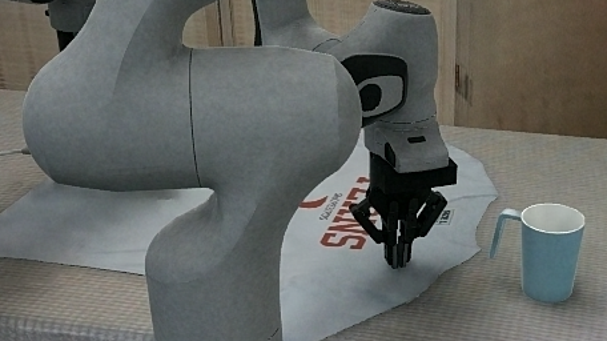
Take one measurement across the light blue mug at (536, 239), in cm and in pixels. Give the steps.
Actual size ≈ 11.8 cm
Edge pixels: (526, 295), (544, 203)
Apparent size = sqrt((544 - 526)^2 + (295 - 203)^2) = 94 px
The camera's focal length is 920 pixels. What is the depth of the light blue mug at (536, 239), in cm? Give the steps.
Depth = focal length * actual size / apparent size = 920 * 11.8 / 94 = 115.5 cm
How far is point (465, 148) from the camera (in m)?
1.586
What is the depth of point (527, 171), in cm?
150.9
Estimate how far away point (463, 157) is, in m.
1.544
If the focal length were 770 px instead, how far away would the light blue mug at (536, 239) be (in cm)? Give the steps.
Depth = focal length * actual size / apparent size = 770 * 11.8 / 94 = 96.7 cm
